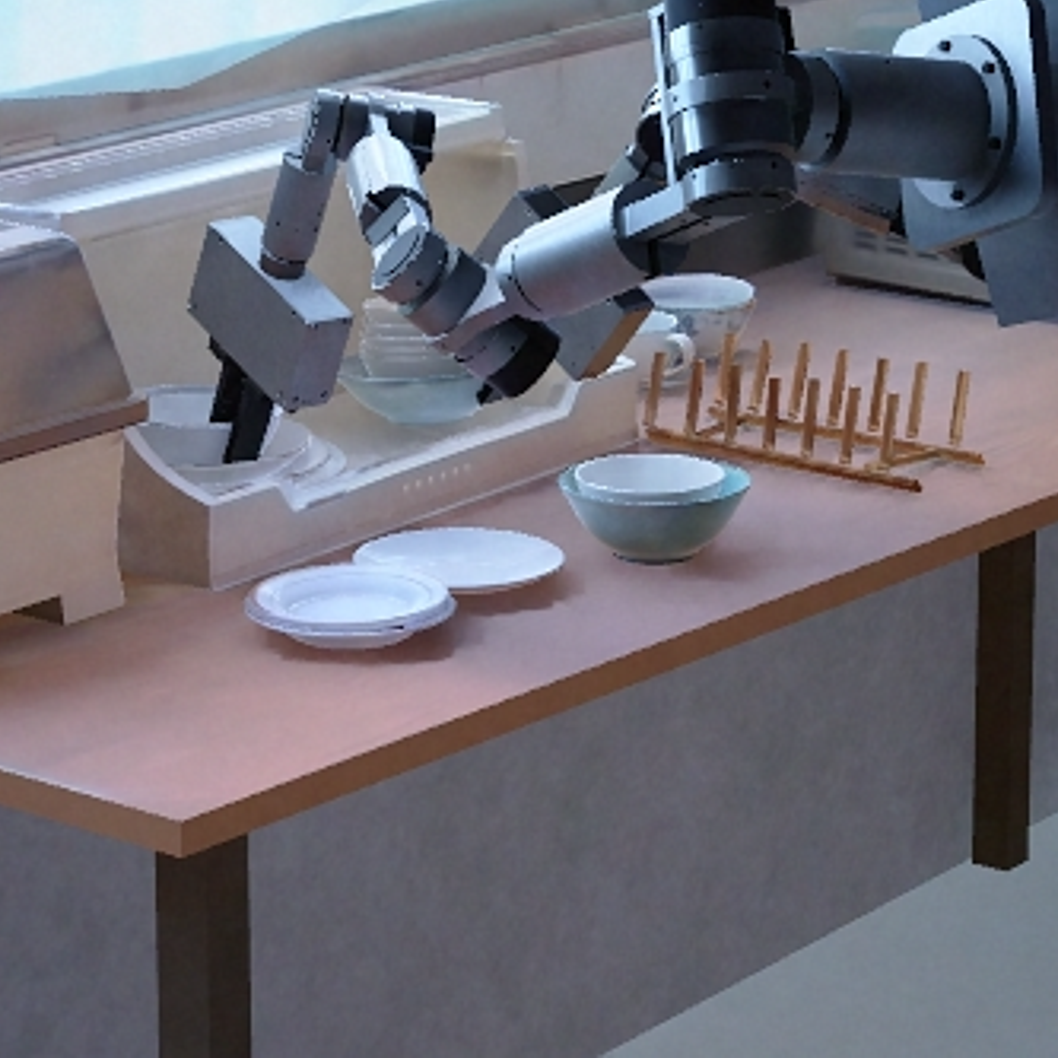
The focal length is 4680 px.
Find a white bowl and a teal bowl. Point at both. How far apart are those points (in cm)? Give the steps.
White bowl: at (624, 471), depth ≈ 369.5 cm
Teal bowl: at (659, 538), depth ≈ 359.5 cm
Gap across the image ≈ 5.4 cm
Depth gap = 369.5 - 359.5 = 10.0 cm
Distance = √(gap across the image² + depth gap²) = √(5.4² + 10.0²) = 11.4 cm
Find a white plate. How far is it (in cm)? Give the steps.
Location: (398, 602)
Edge pixels: (248, 597), (447, 597)
Size in the image = 447 - 248 = 199 px
Actual size ≈ 14.6 cm
Distance = focal length · actual size / size in the image = 4680 · 14.6 / 199 = 343.4 cm
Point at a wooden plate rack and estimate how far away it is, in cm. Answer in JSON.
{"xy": [767, 455], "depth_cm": 390.9}
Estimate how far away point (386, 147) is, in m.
3.429
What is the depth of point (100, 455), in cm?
347.3
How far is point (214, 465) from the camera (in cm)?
364.1
